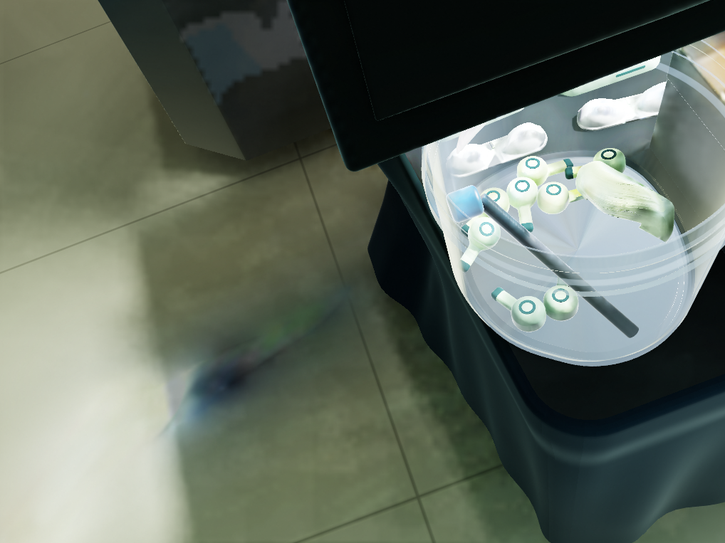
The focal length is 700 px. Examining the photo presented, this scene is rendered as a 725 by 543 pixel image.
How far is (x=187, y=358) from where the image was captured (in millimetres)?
676

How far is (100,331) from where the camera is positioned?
71.6 cm

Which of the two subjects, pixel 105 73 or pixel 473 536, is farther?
pixel 105 73

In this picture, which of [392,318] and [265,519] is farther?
[392,318]

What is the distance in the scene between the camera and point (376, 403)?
23.97 inches

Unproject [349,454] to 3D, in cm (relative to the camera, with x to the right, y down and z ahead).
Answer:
(-1.1, 15.3, 58.9)

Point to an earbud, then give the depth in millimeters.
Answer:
[527,193], 343 millimeters

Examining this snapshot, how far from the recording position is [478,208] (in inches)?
10.72

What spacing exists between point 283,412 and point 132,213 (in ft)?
1.055

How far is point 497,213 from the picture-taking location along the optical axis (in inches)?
10.84

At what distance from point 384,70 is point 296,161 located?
62.1 centimetres

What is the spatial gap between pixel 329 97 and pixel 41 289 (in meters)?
0.678

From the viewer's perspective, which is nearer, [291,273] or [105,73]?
[291,273]

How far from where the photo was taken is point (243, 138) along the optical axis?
28.94 inches

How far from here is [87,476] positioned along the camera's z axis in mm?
631

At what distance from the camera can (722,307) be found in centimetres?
30.5

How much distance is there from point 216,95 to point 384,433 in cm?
35.9

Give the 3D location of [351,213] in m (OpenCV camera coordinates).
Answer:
(-0.011, -0.061, 0.730)
